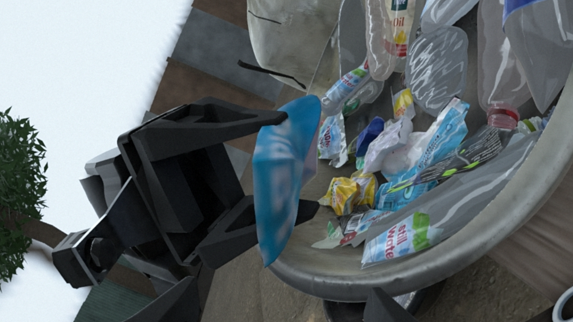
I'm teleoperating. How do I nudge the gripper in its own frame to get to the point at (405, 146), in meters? 0.136 m to the right; 0.054 m down; 0.285 m forward
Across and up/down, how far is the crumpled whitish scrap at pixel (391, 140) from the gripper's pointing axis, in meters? 0.119 m to the right; 0.048 m down
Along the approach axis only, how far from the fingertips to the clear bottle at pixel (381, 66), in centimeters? ~40.1 cm
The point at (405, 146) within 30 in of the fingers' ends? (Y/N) Y
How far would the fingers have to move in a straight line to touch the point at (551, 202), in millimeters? ~245 mm
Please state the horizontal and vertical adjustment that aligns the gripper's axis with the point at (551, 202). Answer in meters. 0.215 m to the right; 0.036 m down
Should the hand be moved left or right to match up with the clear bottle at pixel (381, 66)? right
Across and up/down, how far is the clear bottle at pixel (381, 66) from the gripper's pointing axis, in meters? 0.129 m to the right; 0.025 m up
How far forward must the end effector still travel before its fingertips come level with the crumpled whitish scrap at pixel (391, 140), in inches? ~11.5 in
